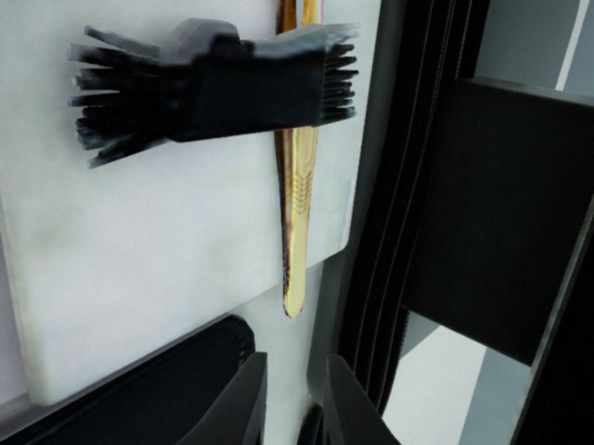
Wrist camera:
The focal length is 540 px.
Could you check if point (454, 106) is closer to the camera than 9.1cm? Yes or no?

No.

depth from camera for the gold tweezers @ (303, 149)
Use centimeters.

10.1cm.

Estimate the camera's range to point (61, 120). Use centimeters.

7.0cm.

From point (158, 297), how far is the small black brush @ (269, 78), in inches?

1.7in.

